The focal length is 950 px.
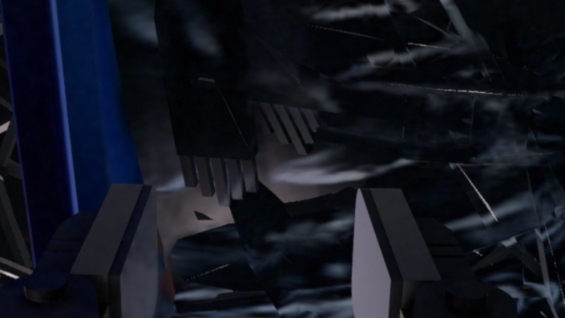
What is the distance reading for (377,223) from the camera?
0.14m

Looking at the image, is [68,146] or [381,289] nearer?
[381,289]

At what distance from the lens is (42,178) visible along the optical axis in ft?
0.67

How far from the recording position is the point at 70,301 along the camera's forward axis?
11.2 cm

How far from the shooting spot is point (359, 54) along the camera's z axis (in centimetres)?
23.9

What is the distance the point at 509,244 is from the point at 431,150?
0.132ft

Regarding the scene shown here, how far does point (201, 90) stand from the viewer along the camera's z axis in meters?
0.25

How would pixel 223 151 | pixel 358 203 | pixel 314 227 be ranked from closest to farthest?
pixel 358 203 → pixel 223 151 → pixel 314 227

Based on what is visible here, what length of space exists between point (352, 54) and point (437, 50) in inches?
0.82

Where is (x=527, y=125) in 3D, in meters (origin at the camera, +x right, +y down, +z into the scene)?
(0.061, -0.008, 0.240)

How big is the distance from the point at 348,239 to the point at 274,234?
2.3 centimetres

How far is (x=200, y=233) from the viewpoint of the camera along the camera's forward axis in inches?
11.99

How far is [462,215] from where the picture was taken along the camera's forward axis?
26.1 centimetres

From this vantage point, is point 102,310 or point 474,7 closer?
point 102,310

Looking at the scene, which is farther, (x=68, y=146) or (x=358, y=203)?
(x=68, y=146)

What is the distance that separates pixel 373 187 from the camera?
0.27m

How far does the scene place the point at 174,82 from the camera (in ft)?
0.82

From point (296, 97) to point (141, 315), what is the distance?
115mm

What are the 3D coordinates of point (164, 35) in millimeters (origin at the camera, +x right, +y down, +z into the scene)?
(-30, -32, 244)

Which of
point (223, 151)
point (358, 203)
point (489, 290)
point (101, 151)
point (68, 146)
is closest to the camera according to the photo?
point (489, 290)

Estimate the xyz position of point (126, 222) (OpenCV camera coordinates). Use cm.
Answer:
(-2.3, 0.9, 13.8)

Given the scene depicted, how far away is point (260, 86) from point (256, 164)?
0.084 ft

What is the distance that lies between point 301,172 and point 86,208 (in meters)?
0.07
